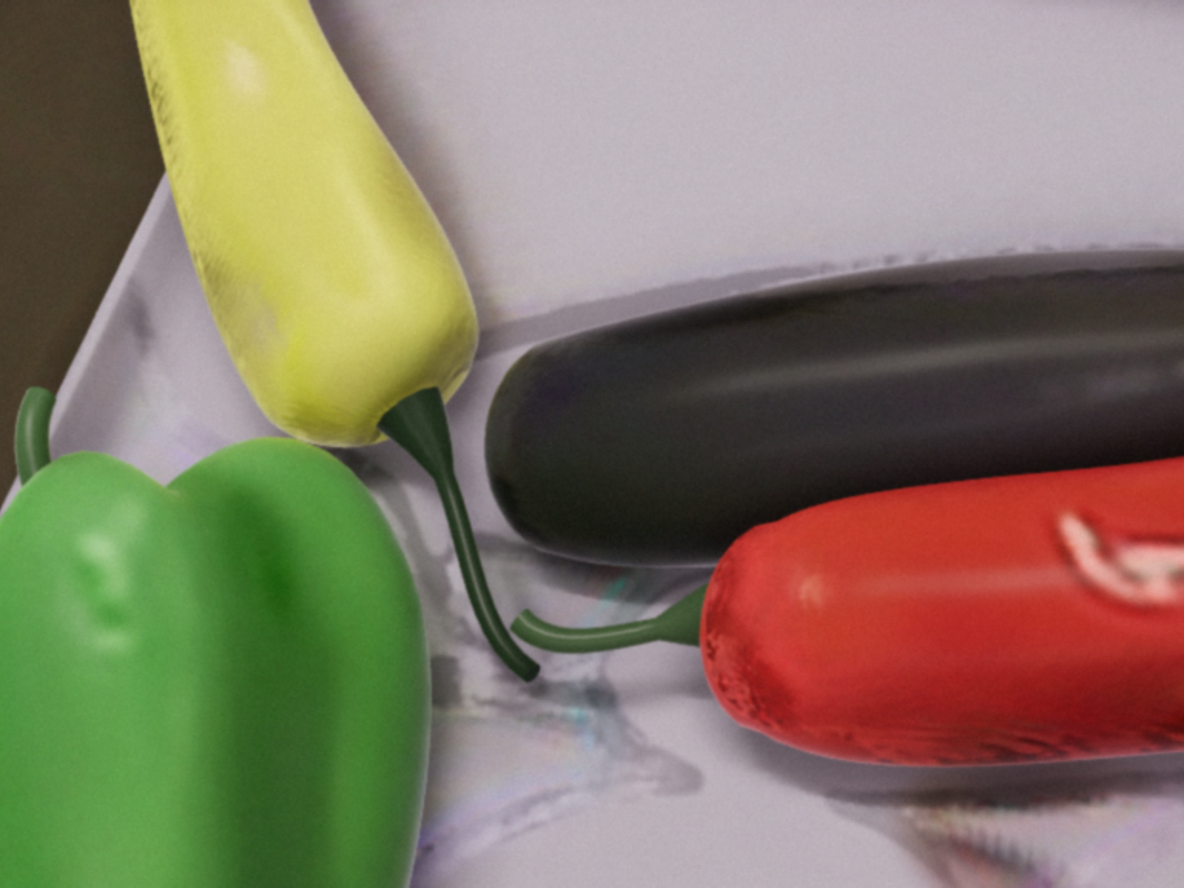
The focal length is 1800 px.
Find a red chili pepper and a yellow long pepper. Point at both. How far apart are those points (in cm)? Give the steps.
Red chili pepper: at (1095, 618), depth ~ 22.8 cm
Yellow long pepper: at (282, 131), depth ~ 28.2 cm
Offset in the image plane ~ 13.4 cm
Depth offset = 28.2 - 22.8 = 5.4 cm
Straight-line distance = sqrt(offset in the image plane**2 + depth offset**2) = sqrt(13.4**2 + 5.4**2) = 14.4 cm
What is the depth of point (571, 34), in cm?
31.9
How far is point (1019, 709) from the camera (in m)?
0.232
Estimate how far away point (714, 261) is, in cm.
29.6
